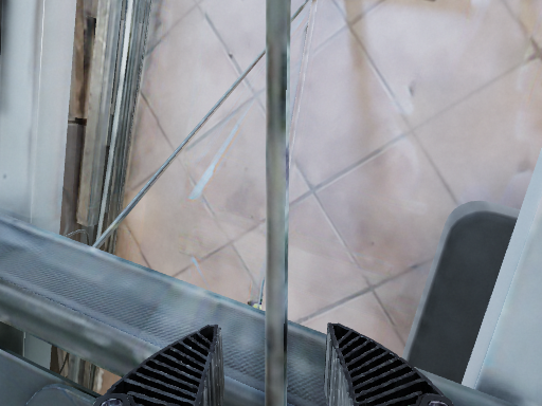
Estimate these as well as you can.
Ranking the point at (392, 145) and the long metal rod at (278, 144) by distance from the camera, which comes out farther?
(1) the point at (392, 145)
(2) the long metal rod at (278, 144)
(1)
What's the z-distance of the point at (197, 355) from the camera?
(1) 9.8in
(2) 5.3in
(2)
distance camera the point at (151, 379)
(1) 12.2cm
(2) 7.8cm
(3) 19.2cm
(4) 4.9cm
(1)
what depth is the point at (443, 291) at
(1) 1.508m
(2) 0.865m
(2)
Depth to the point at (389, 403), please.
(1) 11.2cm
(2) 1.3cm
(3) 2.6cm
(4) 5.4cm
(1)
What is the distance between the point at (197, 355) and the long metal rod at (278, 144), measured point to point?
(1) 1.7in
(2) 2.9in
(2)
